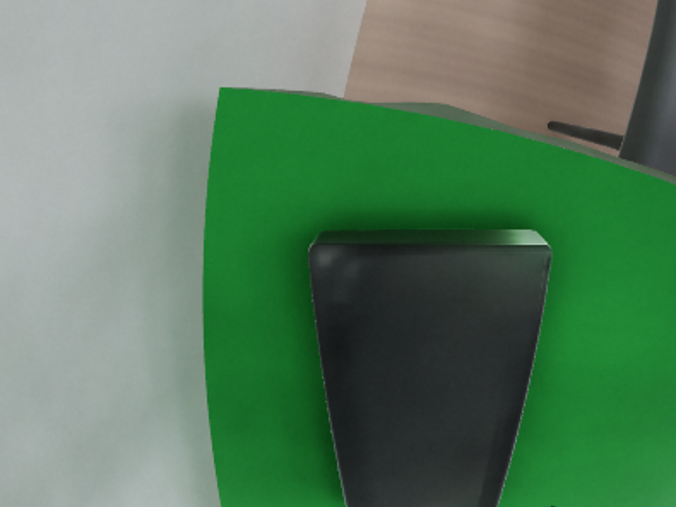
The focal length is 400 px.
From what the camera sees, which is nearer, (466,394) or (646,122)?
(466,394)

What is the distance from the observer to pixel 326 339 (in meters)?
0.137

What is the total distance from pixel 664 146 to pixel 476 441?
0.373m

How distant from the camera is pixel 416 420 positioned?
146 mm

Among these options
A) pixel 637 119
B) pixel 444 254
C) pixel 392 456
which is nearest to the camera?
pixel 444 254

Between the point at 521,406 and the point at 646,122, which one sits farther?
the point at 646,122

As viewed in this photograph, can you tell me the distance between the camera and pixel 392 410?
0.146 m

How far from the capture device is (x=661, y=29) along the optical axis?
0.281 metres

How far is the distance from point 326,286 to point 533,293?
68 millimetres

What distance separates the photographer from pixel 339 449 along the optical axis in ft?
0.520

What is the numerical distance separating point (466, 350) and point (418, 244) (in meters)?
0.042

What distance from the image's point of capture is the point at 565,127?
637 mm

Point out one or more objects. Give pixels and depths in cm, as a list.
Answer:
- black rectangular slab (406, 331): 13.2 cm

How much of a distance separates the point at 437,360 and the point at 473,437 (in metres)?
0.045

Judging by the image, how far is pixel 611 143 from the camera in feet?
1.537

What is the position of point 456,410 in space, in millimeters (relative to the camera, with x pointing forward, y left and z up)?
(142, -44, -61)

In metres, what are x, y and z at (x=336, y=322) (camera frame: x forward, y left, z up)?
(0.134, 0.001, -0.023)

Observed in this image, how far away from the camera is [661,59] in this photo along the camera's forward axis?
285 millimetres
